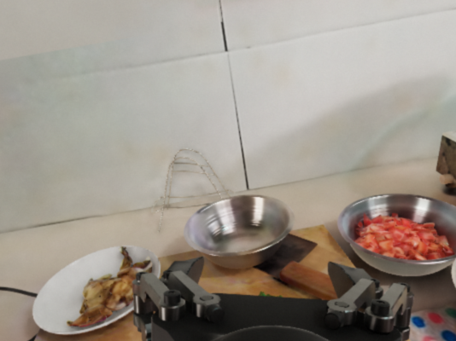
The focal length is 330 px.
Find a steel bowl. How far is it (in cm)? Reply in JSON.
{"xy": [251, 227], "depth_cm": 55.9}
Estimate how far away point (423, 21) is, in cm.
63.1
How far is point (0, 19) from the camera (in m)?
0.566
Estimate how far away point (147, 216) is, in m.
0.736
